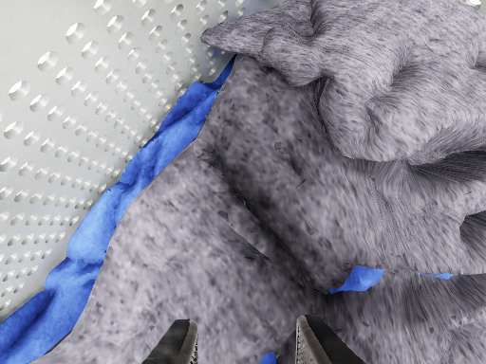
In the photo, the spot at pixel (168, 212) is found to the left of the gripper.
The spot at pixel (343, 81) lies ahead of the gripper tips, along the gripper axis, by 43 mm.
Depth-wise, along the approach, the spot at pixel (398, 287) lies in front of the fingers by 51 mm.
The approach-axis offset between the TCP and the spot at pixel (168, 212) is 58 mm.
In the gripper's frame, the spot at pixel (343, 81) sits relative to its pointing line, up or down, at 75 mm up.
To line up with the spot at pixel (343, 81), the gripper must shift right.
